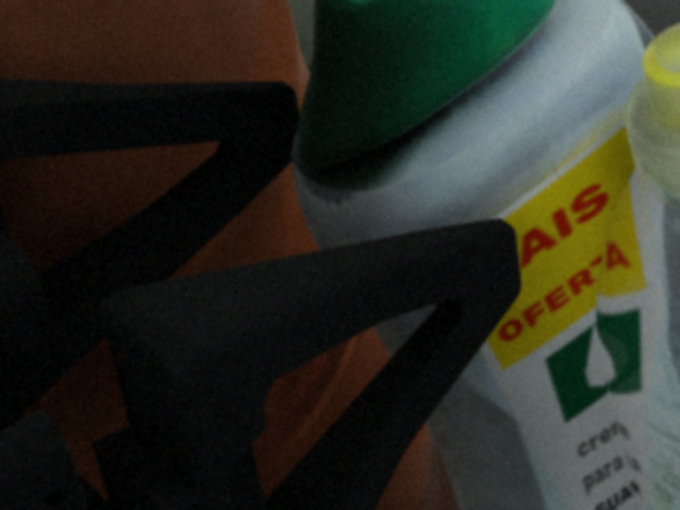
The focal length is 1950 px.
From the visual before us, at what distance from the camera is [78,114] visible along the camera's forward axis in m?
0.333

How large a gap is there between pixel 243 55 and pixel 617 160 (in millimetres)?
107

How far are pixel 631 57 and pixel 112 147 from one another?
0.299 ft

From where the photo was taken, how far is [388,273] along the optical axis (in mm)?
292

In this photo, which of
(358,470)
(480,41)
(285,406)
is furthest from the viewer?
(285,406)

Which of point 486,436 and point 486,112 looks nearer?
point 486,112

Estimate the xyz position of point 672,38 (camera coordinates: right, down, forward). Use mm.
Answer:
(53, -35, 311)

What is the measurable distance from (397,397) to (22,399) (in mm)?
82

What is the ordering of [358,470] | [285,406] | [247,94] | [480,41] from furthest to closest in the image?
1. [285,406]
2. [247,94]
3. [480,41]
4. [358,470]

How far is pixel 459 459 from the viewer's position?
389 millimetres

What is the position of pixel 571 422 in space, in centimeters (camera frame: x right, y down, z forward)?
(4.4, 3.2, 36.8)

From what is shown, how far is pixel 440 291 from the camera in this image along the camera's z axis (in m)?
0.304

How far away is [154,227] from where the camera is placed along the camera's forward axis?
0.355 m

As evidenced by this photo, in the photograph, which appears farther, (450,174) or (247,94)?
(247,94)

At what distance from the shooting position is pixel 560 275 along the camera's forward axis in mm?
341

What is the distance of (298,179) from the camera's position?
1.107 ft

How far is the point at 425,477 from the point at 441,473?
0.092 ft

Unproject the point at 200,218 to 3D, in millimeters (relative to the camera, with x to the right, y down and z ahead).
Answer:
(-25, -7, 358)

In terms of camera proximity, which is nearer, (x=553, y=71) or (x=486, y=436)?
(x=553, y=71)

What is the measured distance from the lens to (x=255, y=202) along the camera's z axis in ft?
1.339

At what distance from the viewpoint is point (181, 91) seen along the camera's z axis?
345 millimetres

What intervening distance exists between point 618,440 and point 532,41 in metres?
0.085

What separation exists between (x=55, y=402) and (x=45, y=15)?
8.0 centimetres
